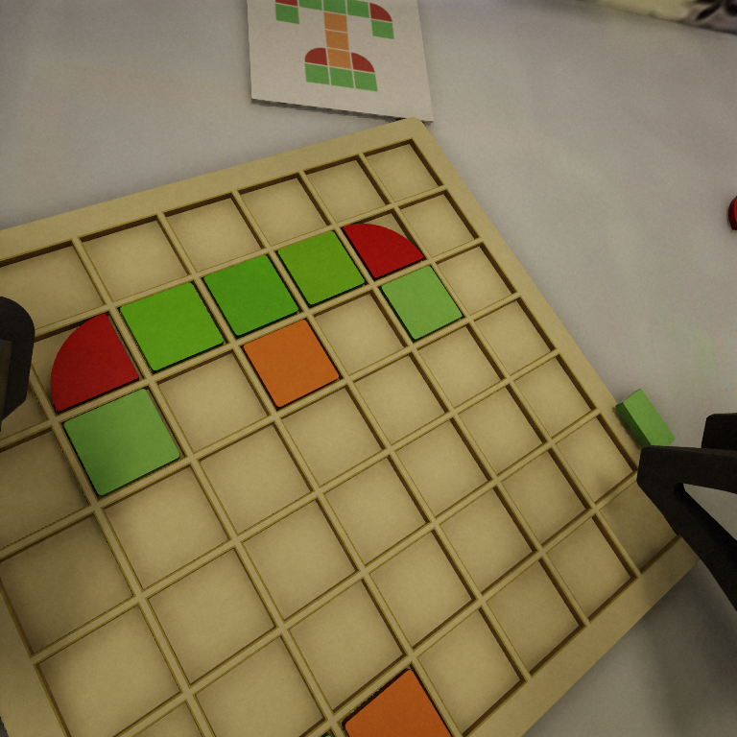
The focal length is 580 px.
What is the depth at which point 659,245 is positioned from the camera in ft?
0.956

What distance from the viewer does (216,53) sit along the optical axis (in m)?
0.251

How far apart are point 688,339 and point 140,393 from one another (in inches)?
9.50

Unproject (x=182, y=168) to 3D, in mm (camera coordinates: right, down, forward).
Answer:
(-72, -78, 224)

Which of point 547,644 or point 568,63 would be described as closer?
point 547,644

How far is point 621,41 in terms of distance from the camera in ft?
1.146

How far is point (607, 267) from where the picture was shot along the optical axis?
27.5 centimetres

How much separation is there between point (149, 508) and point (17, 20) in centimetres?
19.9

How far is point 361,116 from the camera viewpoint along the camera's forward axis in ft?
0.862

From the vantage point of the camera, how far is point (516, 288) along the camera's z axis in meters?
0.242

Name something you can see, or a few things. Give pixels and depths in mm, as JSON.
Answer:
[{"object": "red quarter circle tile", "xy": [90, 353], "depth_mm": 180}, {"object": "green square tile", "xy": [634, 416], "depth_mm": 229}, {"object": "orange tile", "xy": [295, 353], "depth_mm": 200}]

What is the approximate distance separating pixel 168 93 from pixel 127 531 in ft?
0.567

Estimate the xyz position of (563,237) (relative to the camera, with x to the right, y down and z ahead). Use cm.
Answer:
(9.2, -6.2, 27.3)

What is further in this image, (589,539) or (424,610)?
(589,539)

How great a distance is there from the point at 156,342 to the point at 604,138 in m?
0.257

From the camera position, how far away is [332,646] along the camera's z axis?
17.3 cm

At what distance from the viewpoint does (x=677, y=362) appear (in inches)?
10.45
